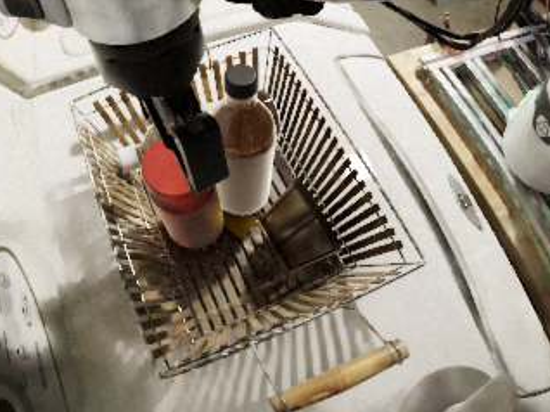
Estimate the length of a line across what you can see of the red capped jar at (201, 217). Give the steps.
True span ~ 6.2 cm
Edges: (164, 223), (222, 214)
Span in the image = sqrt((222 - 164)**2 + (223 - 214)**2) = 59 px
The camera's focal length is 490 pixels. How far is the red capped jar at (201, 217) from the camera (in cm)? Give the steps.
Depth = focal length * true span / span in the image = 490 * 6.2 / 59 = 51.5 cm
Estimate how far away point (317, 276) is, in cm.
50.3
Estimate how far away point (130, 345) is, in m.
0.486
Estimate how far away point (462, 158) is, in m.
0.730
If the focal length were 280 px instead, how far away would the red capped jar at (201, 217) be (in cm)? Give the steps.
Depth = focal length * true span / span in the image = 280 * 6.2 / 59 = 29.4 cm
